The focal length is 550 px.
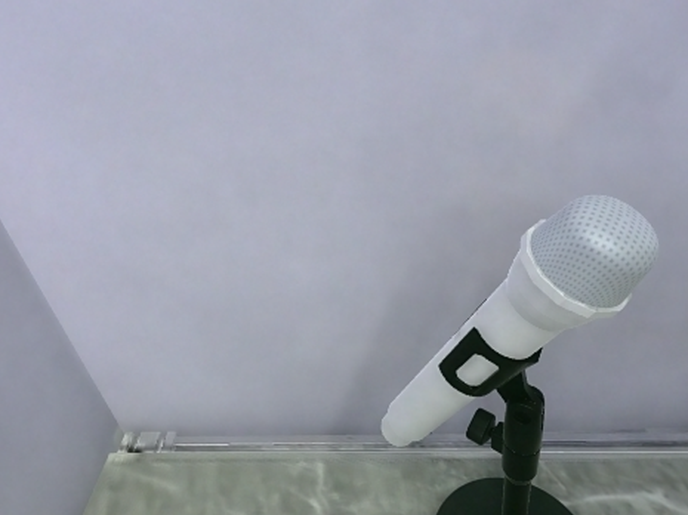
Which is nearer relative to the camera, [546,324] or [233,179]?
[546,324]

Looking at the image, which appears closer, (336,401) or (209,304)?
(209,304)

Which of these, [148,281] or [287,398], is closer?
[148,281]

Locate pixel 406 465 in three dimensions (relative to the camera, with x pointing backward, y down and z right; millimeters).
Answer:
(-503, 185, 54)

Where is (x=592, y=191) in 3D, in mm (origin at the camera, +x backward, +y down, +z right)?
(-400, -46, 171)

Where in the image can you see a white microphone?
[599,255]

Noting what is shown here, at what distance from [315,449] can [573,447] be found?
236 millimetres

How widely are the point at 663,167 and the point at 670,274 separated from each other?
9.7 centimetres

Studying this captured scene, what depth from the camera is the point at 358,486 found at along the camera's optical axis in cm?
49.1

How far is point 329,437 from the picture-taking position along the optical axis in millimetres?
549

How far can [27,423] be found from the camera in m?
0.440

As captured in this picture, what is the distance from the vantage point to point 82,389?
20.32 inches

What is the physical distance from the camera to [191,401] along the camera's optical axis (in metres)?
0.551

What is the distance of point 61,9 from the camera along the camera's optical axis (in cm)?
32.2

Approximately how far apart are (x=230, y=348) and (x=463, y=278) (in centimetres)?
21.7

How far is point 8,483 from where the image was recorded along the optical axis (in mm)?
416

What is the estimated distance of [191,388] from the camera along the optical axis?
53.8 centimetres

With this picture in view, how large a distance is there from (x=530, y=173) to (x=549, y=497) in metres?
0.253
